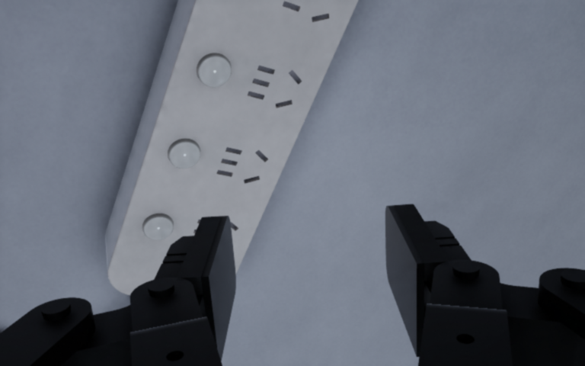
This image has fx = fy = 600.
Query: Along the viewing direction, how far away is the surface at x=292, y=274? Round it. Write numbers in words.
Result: thirty-eight centimetres
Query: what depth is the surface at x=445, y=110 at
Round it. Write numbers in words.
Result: thirty-four centimetres
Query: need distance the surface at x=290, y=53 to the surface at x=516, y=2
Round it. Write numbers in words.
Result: fourteen centimetres
